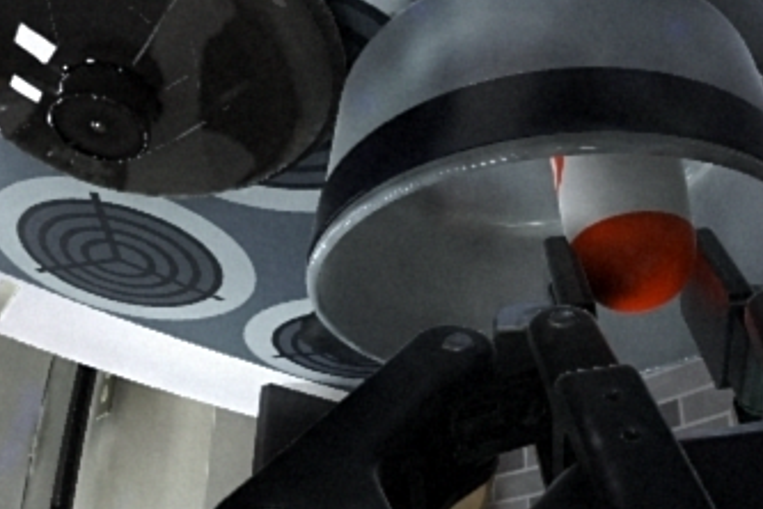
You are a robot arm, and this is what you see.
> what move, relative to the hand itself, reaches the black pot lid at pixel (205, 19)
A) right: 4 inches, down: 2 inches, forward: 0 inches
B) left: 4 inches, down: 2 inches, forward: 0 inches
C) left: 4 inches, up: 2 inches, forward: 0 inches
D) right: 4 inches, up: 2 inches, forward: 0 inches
C) left: 4 inches, up: 2 inches, forward: 0 inches
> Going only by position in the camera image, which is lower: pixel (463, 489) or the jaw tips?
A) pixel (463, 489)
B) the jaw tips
A) pixel (463, 489)
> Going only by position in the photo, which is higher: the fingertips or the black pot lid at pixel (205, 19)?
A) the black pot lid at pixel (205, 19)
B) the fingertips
A) the black pot lid at pixel (205, 19)
